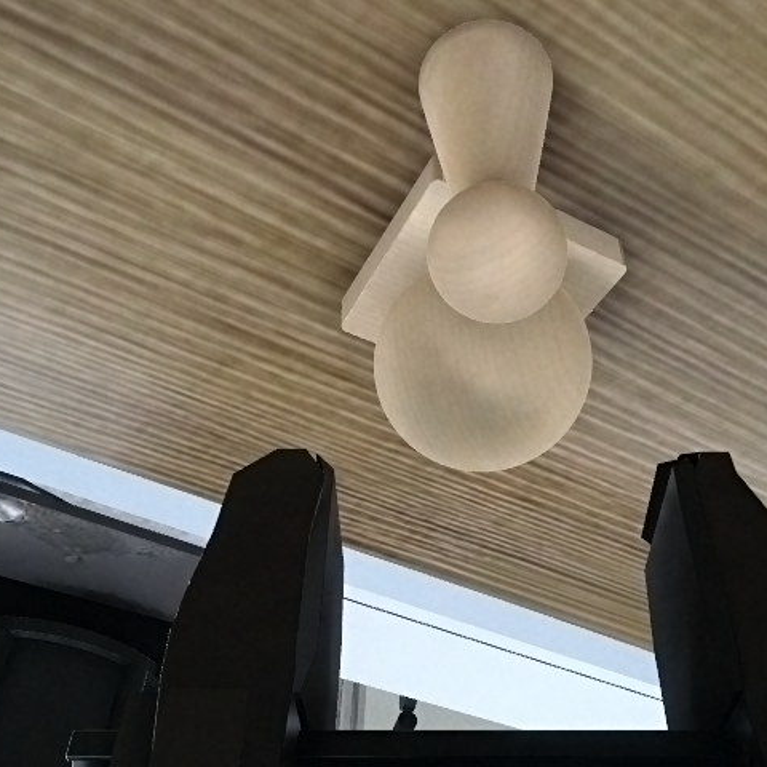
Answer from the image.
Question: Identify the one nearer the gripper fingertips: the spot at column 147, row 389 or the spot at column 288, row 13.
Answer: the spot at column 288, row 13

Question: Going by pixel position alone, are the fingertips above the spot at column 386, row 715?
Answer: yes

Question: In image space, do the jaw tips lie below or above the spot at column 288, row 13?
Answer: below

